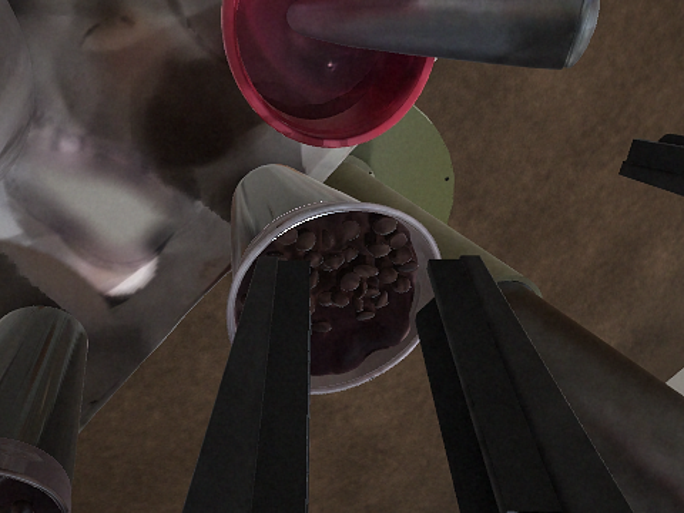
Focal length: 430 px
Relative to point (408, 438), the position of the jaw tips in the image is higher.
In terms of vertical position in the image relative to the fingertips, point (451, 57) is further up.
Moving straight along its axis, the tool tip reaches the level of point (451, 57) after 12.5cm.
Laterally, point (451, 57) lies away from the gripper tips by 4.7cm to the right.
